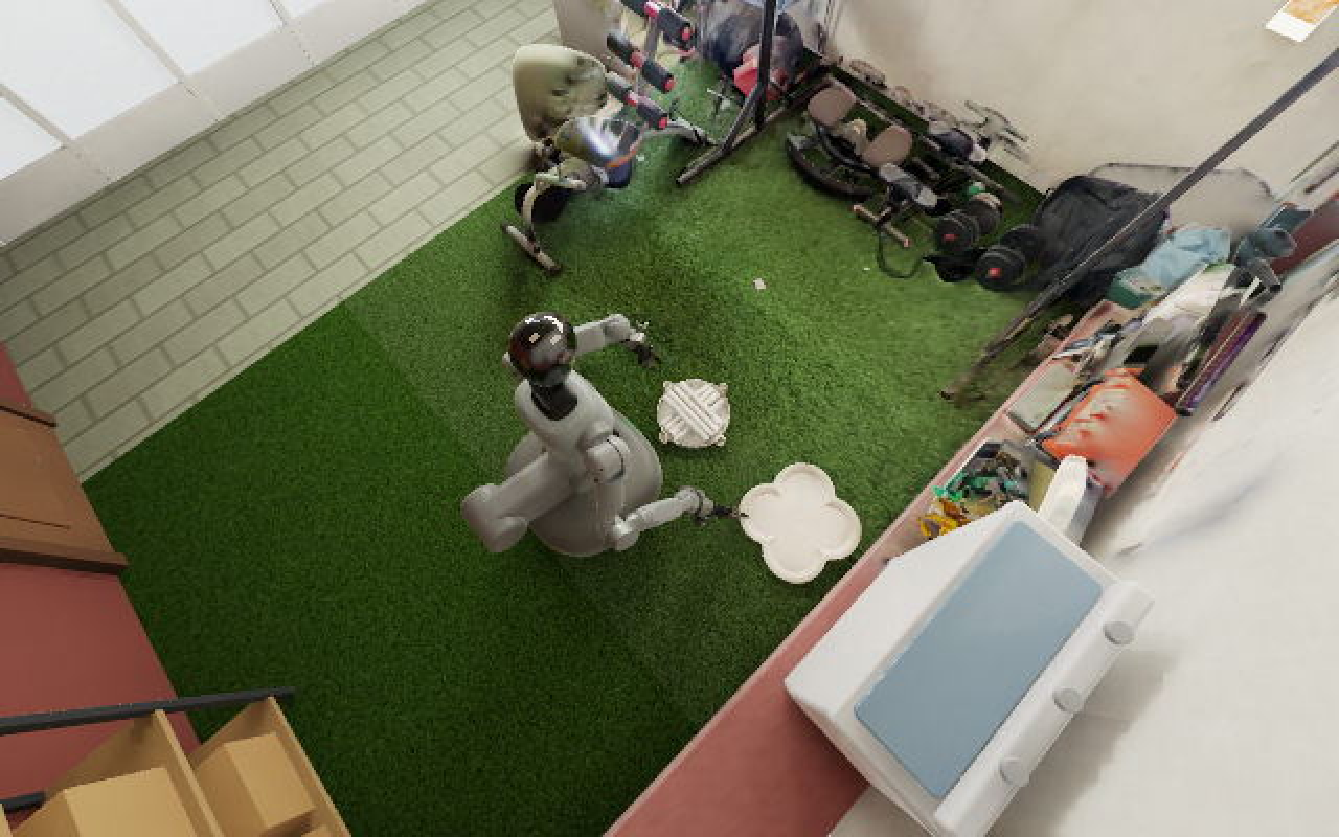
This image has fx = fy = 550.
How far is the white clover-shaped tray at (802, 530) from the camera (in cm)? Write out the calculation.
Real size ≈ 36.2 cm
Edge pixels: (773, 483), (826, 561)
Apparent size = √((826 - 773)² + (561 - 483)²) = 94 px
Distance = focal length × real size / apparent size = 550 × 36.2 / 94 = 211.8 cm
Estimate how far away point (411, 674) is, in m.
2.107
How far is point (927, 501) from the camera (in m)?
2.049
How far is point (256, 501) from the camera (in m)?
2.401
